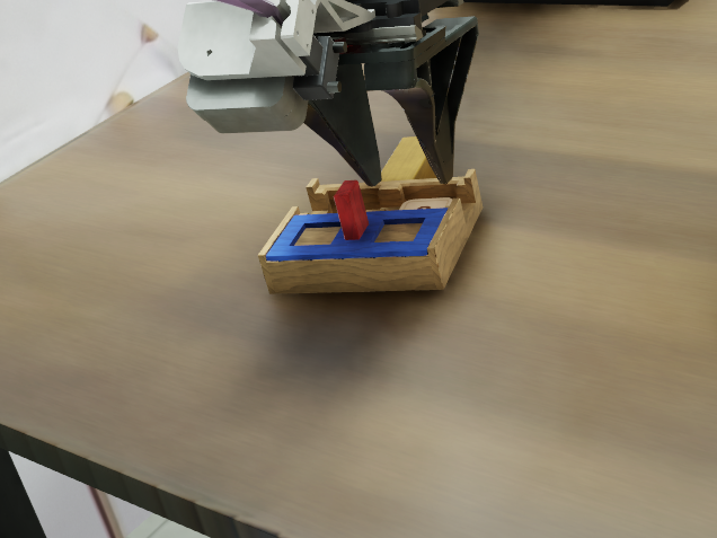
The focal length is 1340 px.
camera-to-wooden box @ (x=372, y=238) distance: 0.635 m
camera-to-point (x=365, y=217) distance: 0.644 m
camera-to-point (x=117, y=275) distance: 0.711 m
